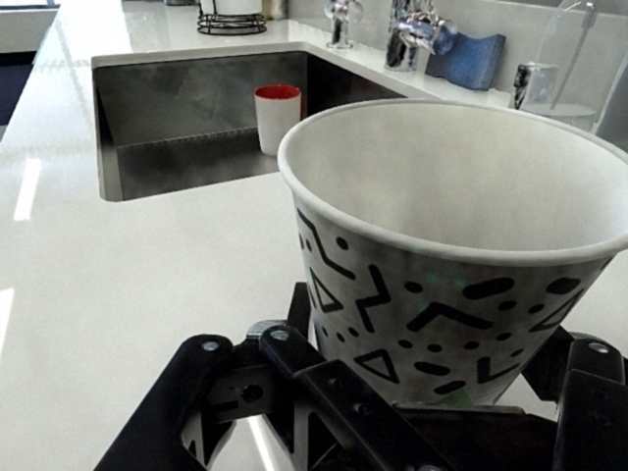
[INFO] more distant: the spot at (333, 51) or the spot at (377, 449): The spot at (333, 51).
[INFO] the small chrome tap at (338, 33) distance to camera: 31.0 in.
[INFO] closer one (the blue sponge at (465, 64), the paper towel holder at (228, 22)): The blue sponge.
